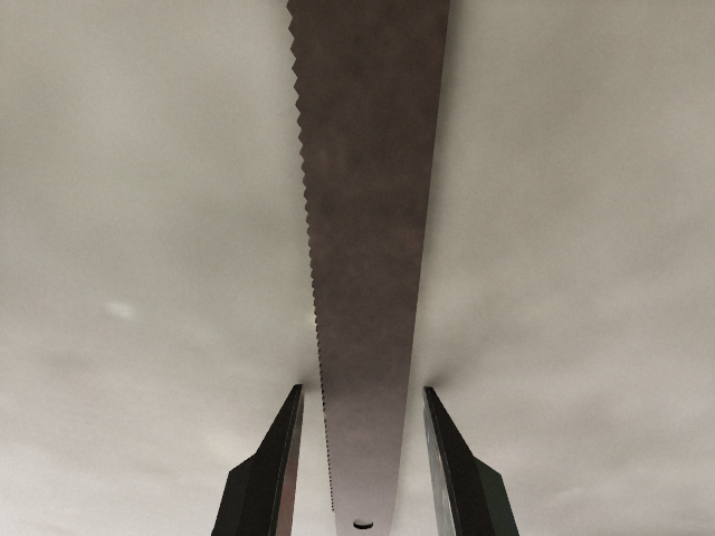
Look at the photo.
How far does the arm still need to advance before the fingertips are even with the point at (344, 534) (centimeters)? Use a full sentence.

In the pointing direction, the distance still to close between the jaws and the point at (344, 534) is 1.2 cm.

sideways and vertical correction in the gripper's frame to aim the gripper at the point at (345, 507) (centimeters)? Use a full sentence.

To center the point at (345, 507) on the tool axis, the gripper moves 0.6 cm to the left and 7.3 cm down.

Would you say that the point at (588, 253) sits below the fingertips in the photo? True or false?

False.

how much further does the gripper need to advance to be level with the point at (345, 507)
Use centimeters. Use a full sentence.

Measured along the approach axis, the fingertips are short of the point at (345, 507) by 0.9 cm.

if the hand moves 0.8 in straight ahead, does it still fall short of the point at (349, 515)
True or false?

false

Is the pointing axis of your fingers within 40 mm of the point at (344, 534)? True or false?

false

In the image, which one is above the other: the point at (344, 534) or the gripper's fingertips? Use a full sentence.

The gripper's fingertips appear above the point at (344, 534) in the image.

